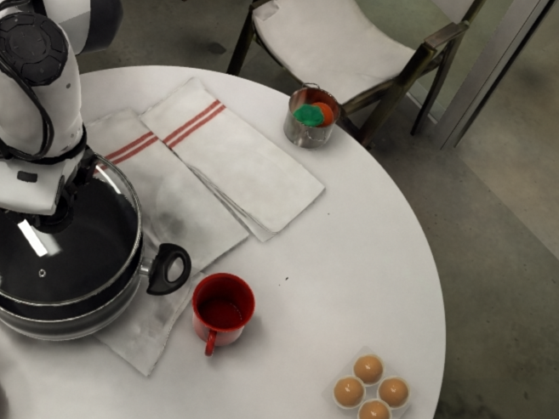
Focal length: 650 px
What's farther from the viewpoint: the small silver pot located at column 299, row 135 or the red mug located at column 220, row 295?
Answer:
small silver pot
What's farther from the viewpoint: the spot at column 499, row 254 or the white towel located at column 191, row 135?
Answer:
spot at column 499, row 254
What's farther from the viewpoint: the spot at column 319, row 14 or the spot at column 206, row 19?
Answer:
spot at column 206, row 19
What's farther from the viewpoint: the spot at column 495, row 389 or the spot at column 556, row 188?
Answer:
spot at column 556, row 188
Distance of the spot at column 225, row 251 from camera < 0.4 m?
Answer:
no
Estimate the real-world distance between the red mug located at column 220, row 295 and the small silver pot located at column 299, row 135. Report lengths in m. A rough figure will do. Just the number.
Answer:
0.3
Let me check the distance from the white towel located at column 191, row 135 to the spot at column 556, row 188. Report lengths in m. A rough figure will do. Just the number.
Answer:
1.5
what depth is the spot at column 373, row 175 at
Report lengths in m. A rough figure will do. Just the number.
Answer:
1.2
